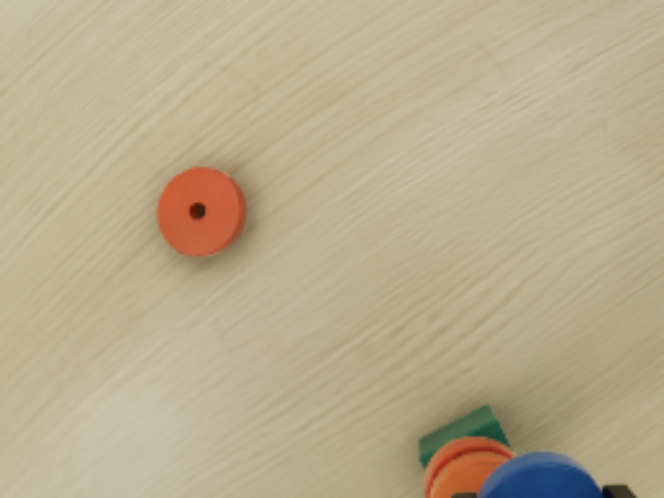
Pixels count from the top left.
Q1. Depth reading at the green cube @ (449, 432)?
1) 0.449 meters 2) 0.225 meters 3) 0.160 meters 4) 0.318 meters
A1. 2)

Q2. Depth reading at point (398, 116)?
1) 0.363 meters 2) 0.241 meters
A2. 2)

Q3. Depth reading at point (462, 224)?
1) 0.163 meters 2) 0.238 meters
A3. 2)

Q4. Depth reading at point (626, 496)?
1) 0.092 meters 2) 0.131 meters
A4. 2)

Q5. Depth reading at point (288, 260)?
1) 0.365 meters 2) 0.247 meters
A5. 2)

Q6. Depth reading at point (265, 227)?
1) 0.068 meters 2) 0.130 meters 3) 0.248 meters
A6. 3)

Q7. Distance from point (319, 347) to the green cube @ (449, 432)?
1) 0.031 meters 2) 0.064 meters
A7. 2)

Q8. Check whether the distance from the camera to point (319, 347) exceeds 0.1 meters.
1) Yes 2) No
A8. 1)

